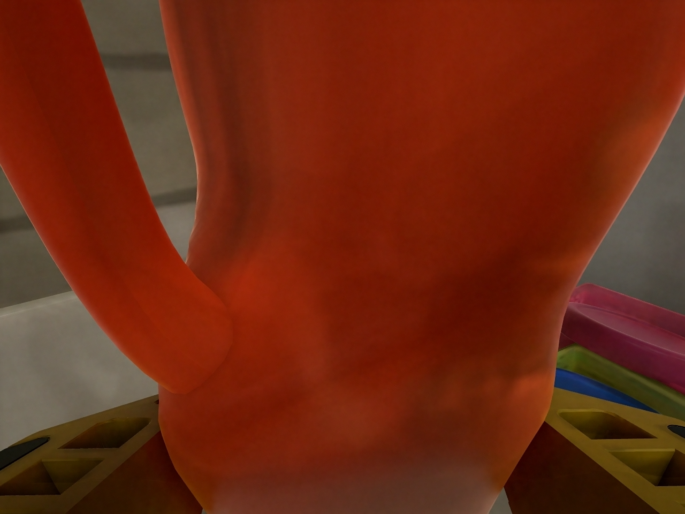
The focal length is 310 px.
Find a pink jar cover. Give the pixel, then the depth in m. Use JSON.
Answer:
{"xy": [619, 342], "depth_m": 0.172}

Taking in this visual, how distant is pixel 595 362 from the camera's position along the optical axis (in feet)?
0.622

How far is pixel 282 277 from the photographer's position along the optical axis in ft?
0.178

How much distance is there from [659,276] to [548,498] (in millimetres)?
329

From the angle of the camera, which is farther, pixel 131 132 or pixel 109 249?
pixel 131 132

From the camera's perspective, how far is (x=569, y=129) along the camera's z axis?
29 mm

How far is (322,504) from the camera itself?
0.057 metres

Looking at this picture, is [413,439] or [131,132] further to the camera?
[131,132]

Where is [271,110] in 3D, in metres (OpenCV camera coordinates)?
(-0.012, -0.024, 0.052)

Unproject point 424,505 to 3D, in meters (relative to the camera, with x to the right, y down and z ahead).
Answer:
(0.016, 0.050, 0.063)

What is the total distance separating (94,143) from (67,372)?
0.218 m

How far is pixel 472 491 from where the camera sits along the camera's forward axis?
2.45 inches

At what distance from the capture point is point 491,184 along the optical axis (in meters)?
0.035

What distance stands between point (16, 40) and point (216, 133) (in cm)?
3.6

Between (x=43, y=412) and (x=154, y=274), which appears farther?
(x=43, y=412)

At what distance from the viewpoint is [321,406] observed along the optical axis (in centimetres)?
4.4

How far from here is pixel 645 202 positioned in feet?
0.901

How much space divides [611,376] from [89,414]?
0.318m
